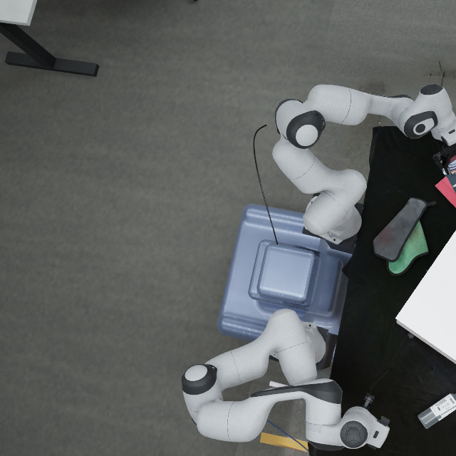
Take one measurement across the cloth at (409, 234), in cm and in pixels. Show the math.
Actual size ≈ 18.3 cm
Opposite edges: (392, 219), (428, 251)
Size in the image = sqrt((428 - 392)^2 + (251 - 219)^2) = 48 px
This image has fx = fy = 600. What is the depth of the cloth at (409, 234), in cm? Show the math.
Distance from the camera = focal length * actual size / size in the image = 600 * 18.3 / 48 = 228.8 cm
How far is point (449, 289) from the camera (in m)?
1.697
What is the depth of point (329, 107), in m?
1.784
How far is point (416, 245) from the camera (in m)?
2.281
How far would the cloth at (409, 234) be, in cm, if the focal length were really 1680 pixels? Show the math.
Distance from the camera = focal length * actual size / size in the image = 1680 * 18.3 / 48 = 640.5 cm
